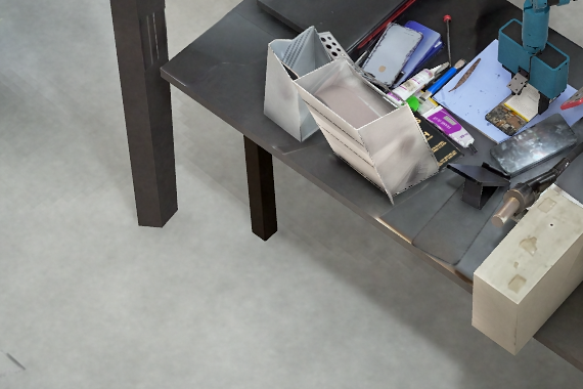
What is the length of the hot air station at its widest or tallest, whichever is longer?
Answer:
0.9 ft
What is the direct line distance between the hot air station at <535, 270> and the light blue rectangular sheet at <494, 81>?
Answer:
1.9 ft
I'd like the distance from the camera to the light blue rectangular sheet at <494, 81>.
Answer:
15.1 ft
